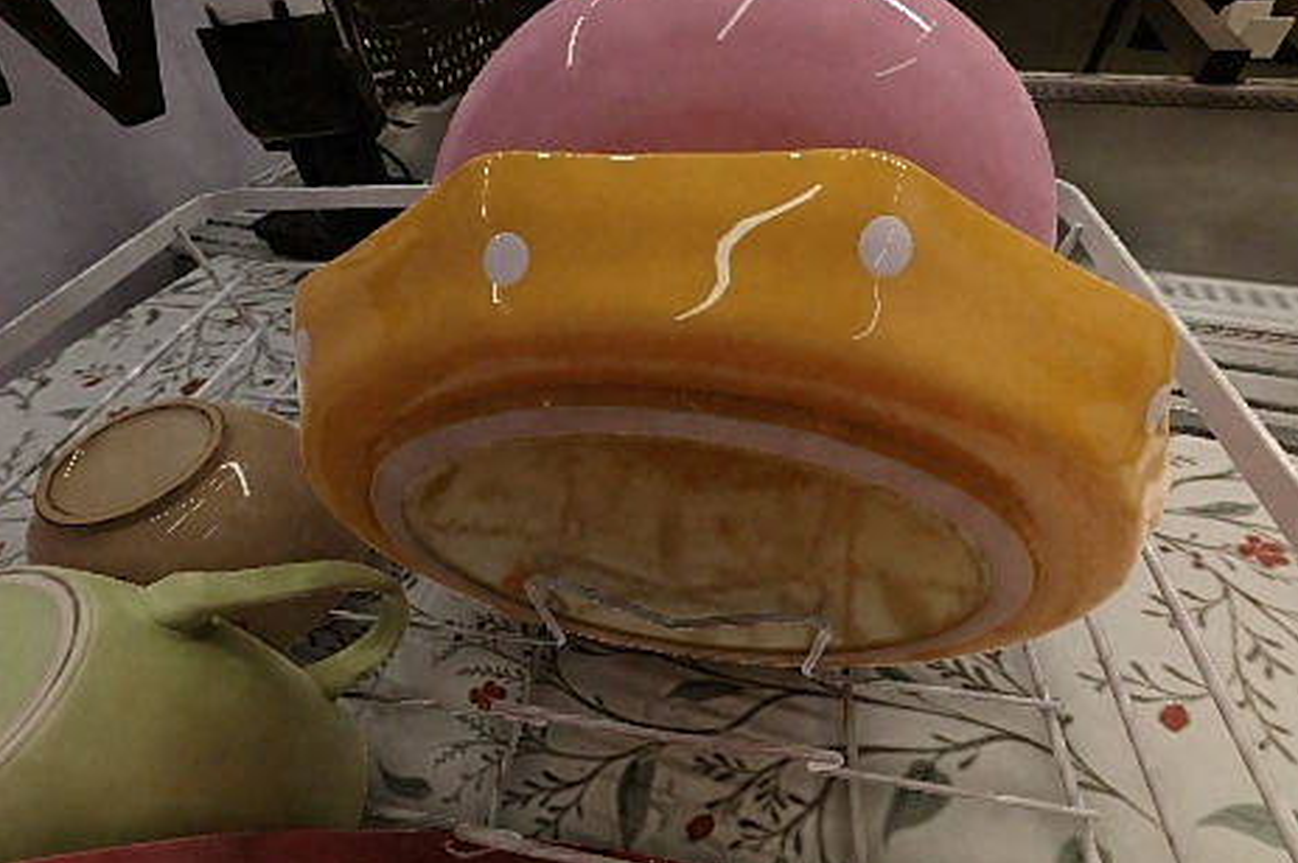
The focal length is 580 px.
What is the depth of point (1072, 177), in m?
0.463
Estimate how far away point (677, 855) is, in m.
0.188
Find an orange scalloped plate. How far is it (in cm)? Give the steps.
Pixel: (937, 472)
Opposite edges: (299, 407), (1168, 407)
Span in pixels = 1168 - 299 = 869 px
Physical span ≈ 13.3 cm
Distance = focal length · physical span / span in pixels = 580 · 13.3 / 869 = 8.9 cm
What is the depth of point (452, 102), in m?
0.734
